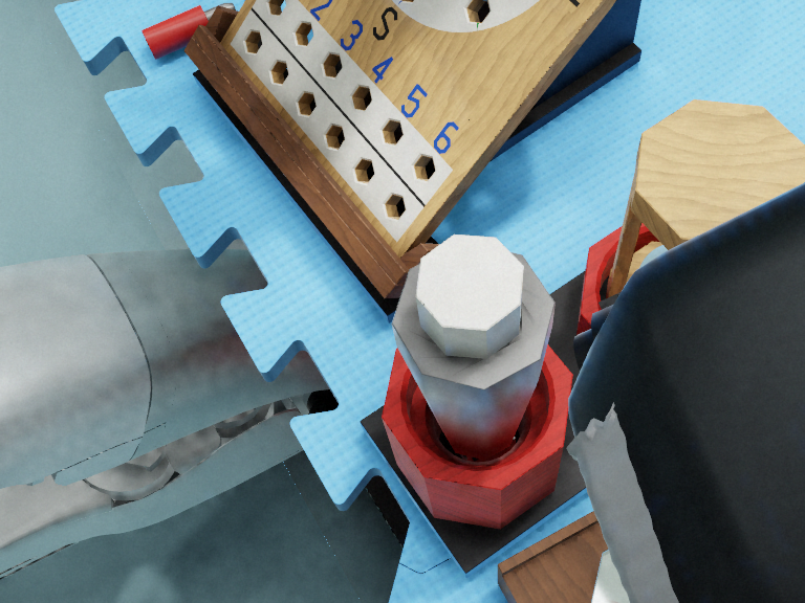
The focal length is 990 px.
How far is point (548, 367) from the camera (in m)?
0.285
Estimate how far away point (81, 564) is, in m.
0.699
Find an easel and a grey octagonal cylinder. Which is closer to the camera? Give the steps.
Easel: at (373, 280), depth ≈ 34.4 cm
Grey octagonal cylinder: at (460, 277), depth ≈ 21.9 cm
Comparison: 21.9 < 34.4
Closer to the camera: grey octagonal cylinder
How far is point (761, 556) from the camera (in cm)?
9.4
